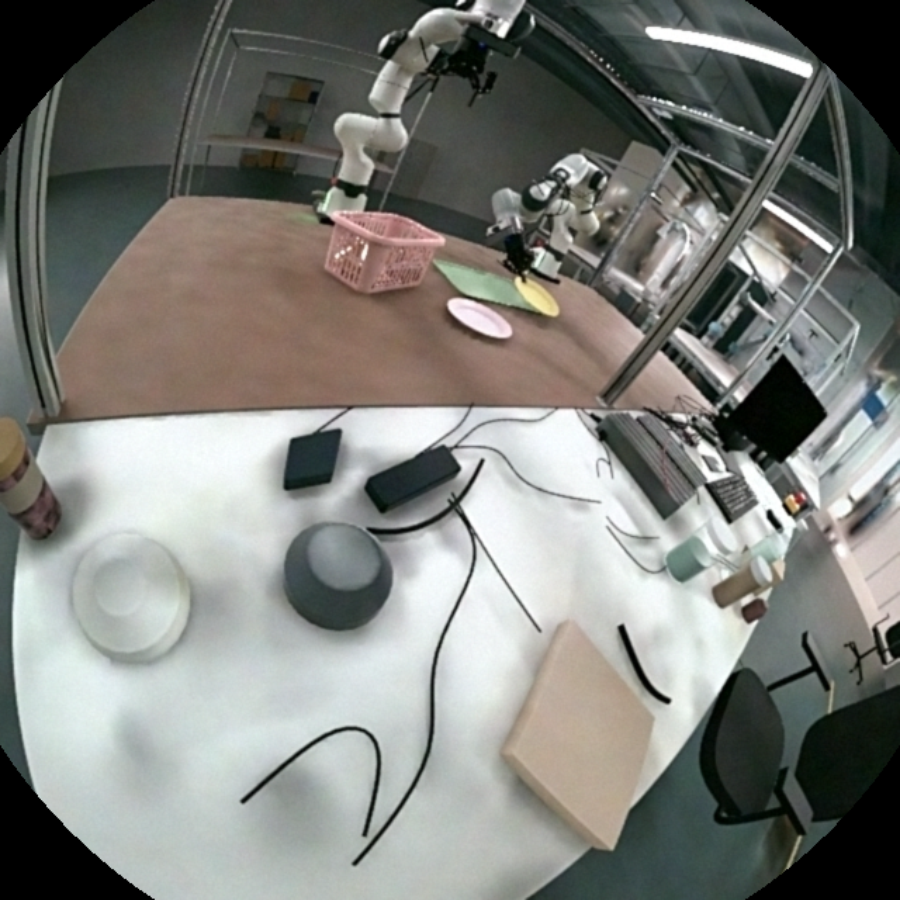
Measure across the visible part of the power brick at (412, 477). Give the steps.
Real span ≈ 5.0 cm
Edge pixels: (404, 461), (421, 494)
Span in the image = √((421 - 404)² + (494 - 461)²) = 37 px
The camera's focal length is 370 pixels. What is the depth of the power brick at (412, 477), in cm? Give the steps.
Depth = focal length · real span / span in the image = 370 · 5.0 / 37 = 50.0 cm
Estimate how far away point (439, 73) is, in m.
0.48
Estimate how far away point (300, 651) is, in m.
0.30
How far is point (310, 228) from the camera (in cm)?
101.5
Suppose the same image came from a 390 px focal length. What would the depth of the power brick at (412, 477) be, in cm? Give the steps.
Depth = focal length · real span / span in the image = 390 · 5.0 / 37 = 52.7 cm
